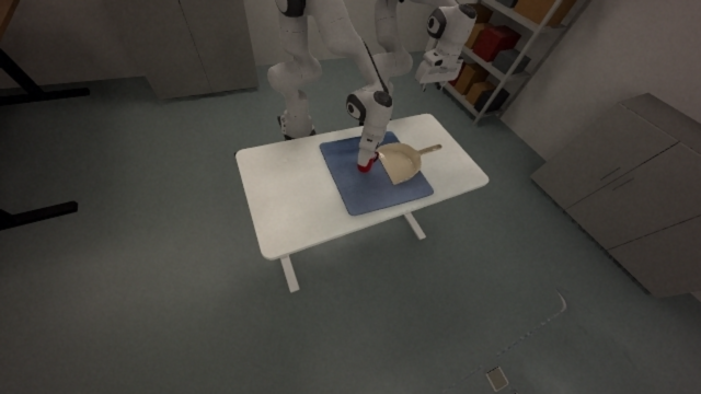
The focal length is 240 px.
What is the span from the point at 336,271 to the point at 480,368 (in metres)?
0.992

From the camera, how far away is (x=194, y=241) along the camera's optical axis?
5.174ft

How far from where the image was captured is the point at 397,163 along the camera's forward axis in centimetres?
118.2

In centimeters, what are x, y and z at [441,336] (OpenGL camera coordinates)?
(55.2, -84.3, -145.8)

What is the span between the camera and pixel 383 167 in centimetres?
115.9

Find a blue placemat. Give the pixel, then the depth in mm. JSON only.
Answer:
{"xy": [376, 193], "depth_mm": 1069}

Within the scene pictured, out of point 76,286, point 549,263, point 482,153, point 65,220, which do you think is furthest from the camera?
point 482,153

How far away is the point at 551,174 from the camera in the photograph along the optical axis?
2117 mm

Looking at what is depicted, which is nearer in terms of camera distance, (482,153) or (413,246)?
(413,246)

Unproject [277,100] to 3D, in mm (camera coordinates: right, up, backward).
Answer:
(-751, 1000, -2493)

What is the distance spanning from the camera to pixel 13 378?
3.667 feet

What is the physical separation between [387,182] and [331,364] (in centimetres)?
103.3

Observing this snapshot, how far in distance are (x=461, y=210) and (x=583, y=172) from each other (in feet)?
3.185

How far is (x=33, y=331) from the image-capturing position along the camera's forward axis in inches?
48.02

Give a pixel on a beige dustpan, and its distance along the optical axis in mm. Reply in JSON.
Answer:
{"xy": [399, 165], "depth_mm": 1176}

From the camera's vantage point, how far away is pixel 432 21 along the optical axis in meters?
0.889

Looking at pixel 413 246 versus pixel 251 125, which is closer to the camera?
pixel 413 246

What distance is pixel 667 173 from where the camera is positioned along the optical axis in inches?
60.12

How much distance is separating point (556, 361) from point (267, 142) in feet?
8.427
